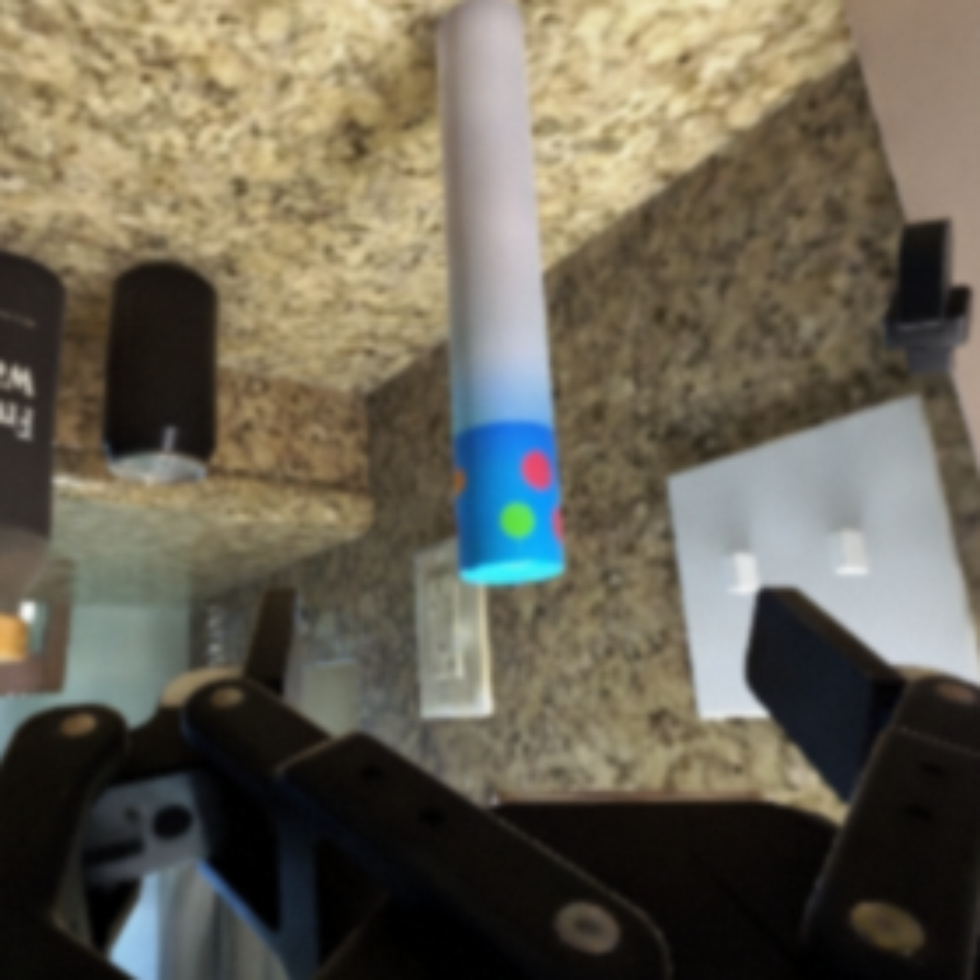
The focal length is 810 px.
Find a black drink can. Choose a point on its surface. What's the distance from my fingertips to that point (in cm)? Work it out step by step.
Where the fingertips would meet: at (514, 598), depth ≈ 17.0 cm
Black drink can: at (173, 432), depth ≈ 44.3 cm
Forward = object depth − fingertip depth = 44.3 − 17.0 = 27.3 cm
Right of the fingertips ≈ -13.9 cm
Down from the fingertips ≈ -5.9 cm
Distance = √(forward² + right² + down²) = √(27.3² + (-13.9)² + (-5.9)²) = 31.2 cm
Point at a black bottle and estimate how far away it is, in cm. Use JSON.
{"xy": [19, 348], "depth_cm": 44.8}
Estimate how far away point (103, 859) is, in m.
0.10
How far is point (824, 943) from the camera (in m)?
0.07
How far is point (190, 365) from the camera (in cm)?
45.8
